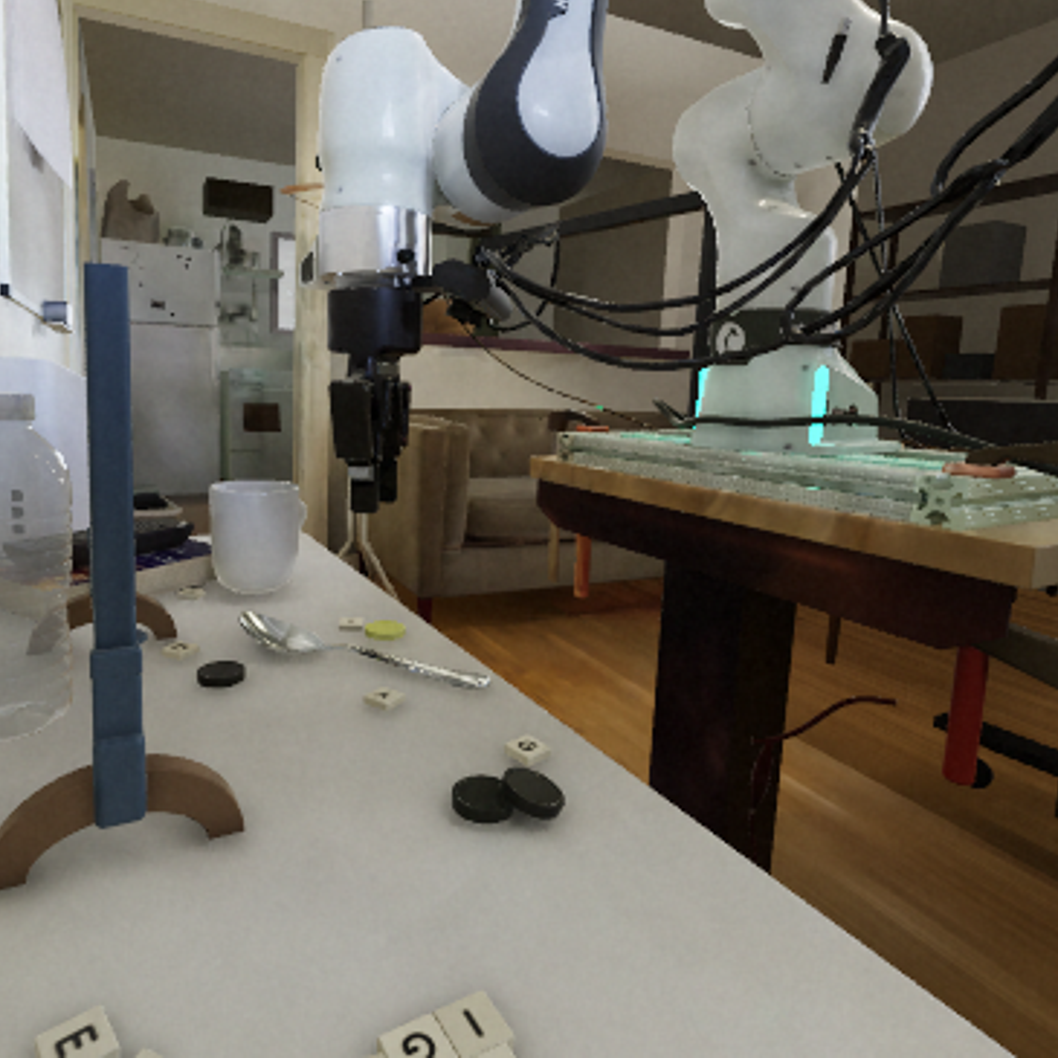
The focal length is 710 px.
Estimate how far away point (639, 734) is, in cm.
171.6
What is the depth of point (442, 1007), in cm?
23.5
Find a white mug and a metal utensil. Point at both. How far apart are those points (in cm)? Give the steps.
White mug: at (271, 552), depth ≈ 65.3 cm
Metal utensil: at (282, 639), depth ≈ 54.6 cm
Difference in the image plane ≈ 6.6 cm
Depth difference = 65.3 − 54.6 = 10.7 cm
Distance = √(difference in the image plane² + depth difference²) = √(6.6² + 10.7²) = 12.6 cm
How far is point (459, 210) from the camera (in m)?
0.560
